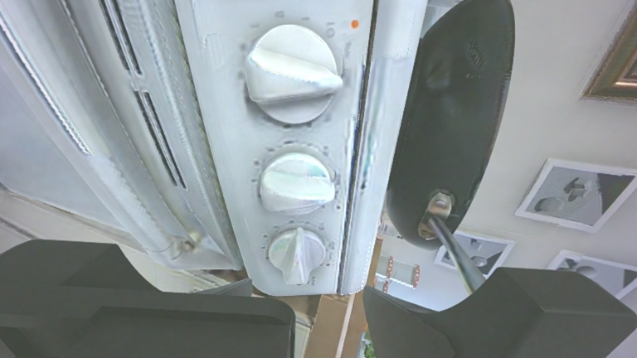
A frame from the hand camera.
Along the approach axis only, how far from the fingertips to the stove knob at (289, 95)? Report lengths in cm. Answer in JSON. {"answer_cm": 1.3}
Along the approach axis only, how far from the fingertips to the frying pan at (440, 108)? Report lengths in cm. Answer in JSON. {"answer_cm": 7.8}
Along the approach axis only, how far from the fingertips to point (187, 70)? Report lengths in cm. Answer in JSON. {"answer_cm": 5.8}
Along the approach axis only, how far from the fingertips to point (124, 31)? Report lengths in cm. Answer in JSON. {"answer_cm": 5.0}
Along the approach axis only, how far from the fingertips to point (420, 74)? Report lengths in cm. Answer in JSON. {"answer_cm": 12.0}
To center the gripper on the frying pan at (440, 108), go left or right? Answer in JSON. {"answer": "right"}
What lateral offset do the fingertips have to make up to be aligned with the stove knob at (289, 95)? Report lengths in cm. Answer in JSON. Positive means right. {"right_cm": -0.8}
